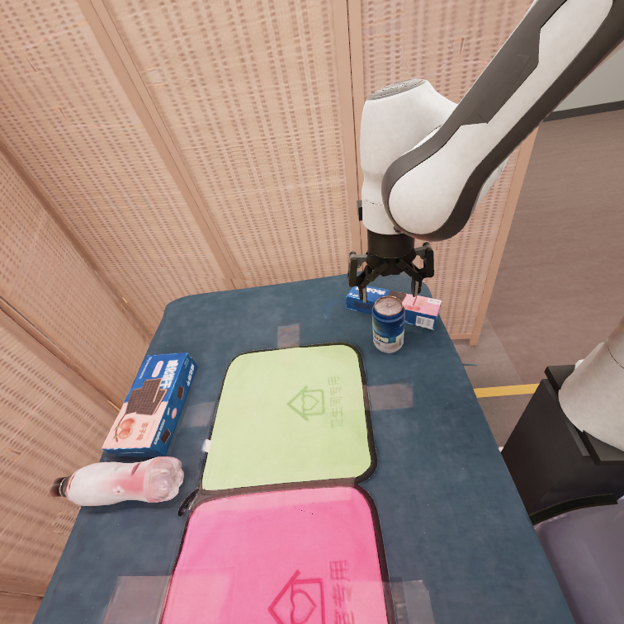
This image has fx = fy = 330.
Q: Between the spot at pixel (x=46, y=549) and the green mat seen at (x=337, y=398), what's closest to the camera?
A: the green mat seen at (x=337, y=398)
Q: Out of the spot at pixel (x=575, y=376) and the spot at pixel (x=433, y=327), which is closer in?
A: the spot at pixel (x=575, y=376)
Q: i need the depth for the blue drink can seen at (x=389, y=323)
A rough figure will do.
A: approximately 25 in
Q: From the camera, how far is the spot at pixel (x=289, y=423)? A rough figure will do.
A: approximately 24 in
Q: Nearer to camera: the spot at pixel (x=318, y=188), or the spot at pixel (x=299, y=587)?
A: the spot at pixel (x=299, y=587)
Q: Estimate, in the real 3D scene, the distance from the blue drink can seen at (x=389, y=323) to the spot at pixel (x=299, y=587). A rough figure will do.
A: approximately 17 in
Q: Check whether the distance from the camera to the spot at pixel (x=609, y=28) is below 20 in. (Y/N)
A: Y
